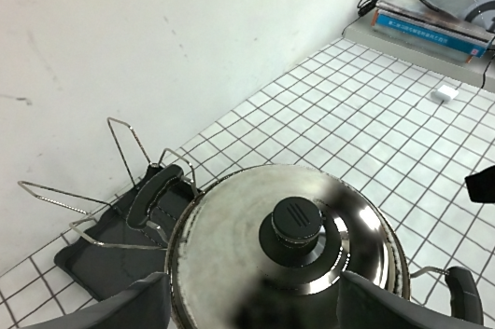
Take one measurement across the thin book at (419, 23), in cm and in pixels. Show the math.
Physical size ≈ 26.9 cm
Edge pixels: (378, 12), (488, 44)
Apparent size = √((488 - 378)² + (44 - 12)²) = 115 px
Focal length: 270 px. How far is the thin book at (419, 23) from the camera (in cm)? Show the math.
Depth = focal length · physical size / apparent size = 270 · 26.9 / 115 = 63.2 cm
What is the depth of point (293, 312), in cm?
19.0
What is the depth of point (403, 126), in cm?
53.9
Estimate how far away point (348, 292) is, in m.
0.102
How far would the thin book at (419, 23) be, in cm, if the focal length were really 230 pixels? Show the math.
Depth = focal length · physical size / apparent size = 230 · 26.9 / 115 = 53.8 cm
